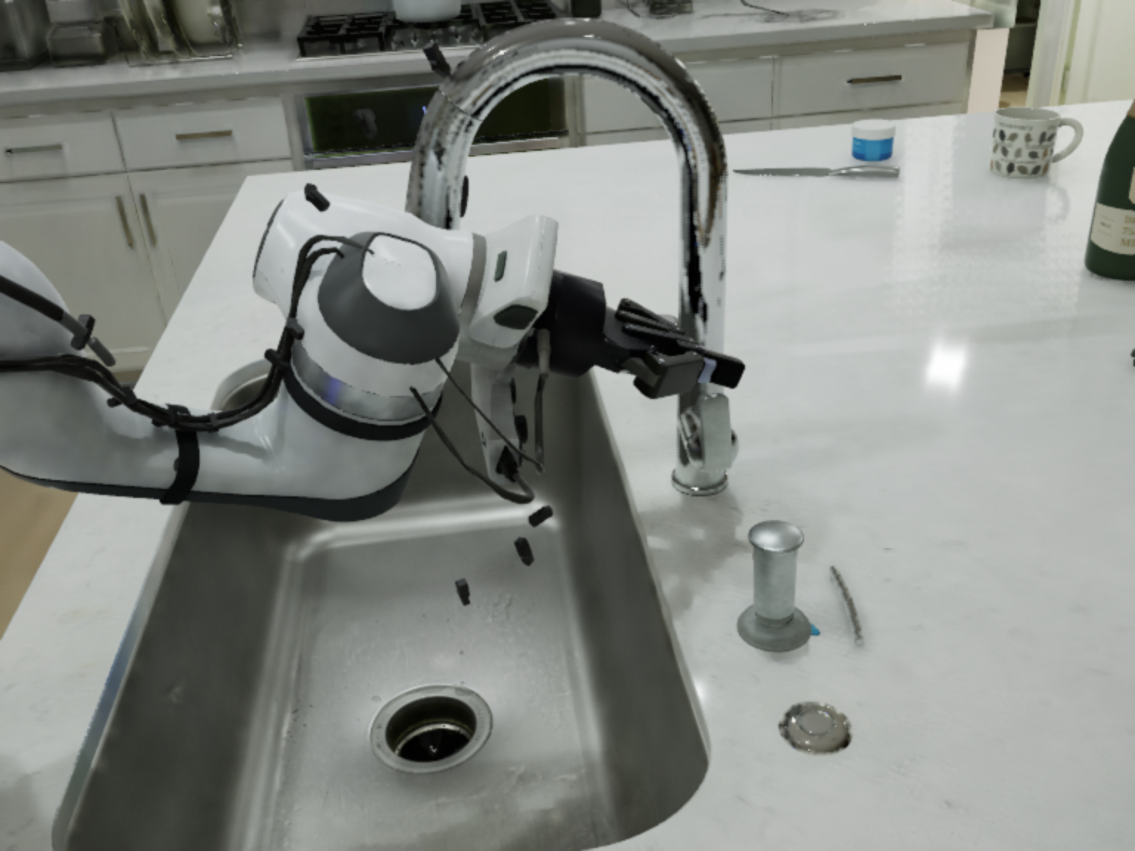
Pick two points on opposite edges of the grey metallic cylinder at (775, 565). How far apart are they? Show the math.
True size ≈ 7.0 cm
Edge pixels: (775, 520), (775, 619)
Size in pixels = 619 - 520 = 99 px
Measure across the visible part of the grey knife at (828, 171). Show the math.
True size ≈ 26.1 cm
Edge pixels: (734, 171), (900, 171)
Size in pixels = 900 - 734 = 166 px
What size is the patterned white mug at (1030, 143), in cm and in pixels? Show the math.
True size ≈ 12.6 cm
Edge pixels: (992, 140), (1075, 147)
Size in pixels = sqrt((1075 - 992)^2 + (147 - 140)^2) = 83 px
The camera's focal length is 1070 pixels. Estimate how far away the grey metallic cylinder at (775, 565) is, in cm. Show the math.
Depth = focal length * true size / size in pixels = 1070 * 7.0 / 99 = 75.7 cm
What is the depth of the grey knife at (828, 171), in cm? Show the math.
Depth = focal length * true size / size in pixels = 1070 * 26.1 / 166 = 168.2 cm
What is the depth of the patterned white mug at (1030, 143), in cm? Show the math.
Depth = focal length * true size / size in pixels = 1070 * 12.6 / 83 = 162.4 cm
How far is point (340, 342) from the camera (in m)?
0.62
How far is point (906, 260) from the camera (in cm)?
139.1
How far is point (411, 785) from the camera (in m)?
0.99
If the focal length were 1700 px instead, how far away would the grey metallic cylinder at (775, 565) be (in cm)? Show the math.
Depth = focal length * true size / size in pixels = 1700 * 7.0 / 99 = 120.2 cm
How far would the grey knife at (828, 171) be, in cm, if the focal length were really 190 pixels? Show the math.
Depth = focal length * true size / size in pixels = 190 * 26.1 / 166 = 29.9 cm
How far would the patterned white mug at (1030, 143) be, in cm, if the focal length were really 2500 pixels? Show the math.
Depth = focal length * true size / size in pixels = 2500 * 12.6 / 83 = 379.5 cm
